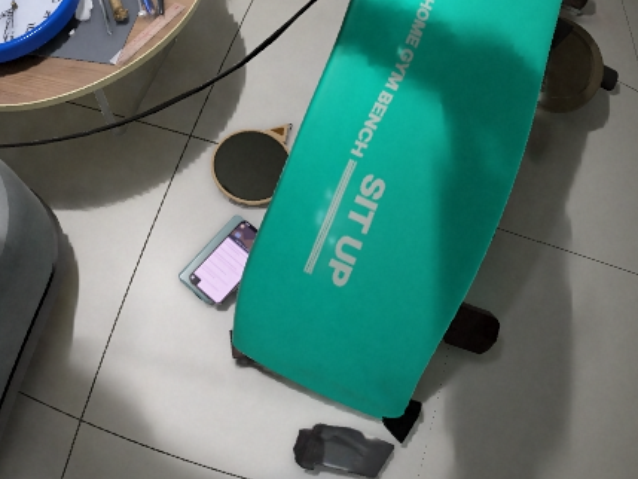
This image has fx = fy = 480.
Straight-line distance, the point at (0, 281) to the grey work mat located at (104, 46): 392 millimetres.
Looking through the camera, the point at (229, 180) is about 906 millimetres away.
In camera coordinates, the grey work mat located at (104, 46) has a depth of 659 millimetres.
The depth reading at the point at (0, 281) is 565 millimetres.
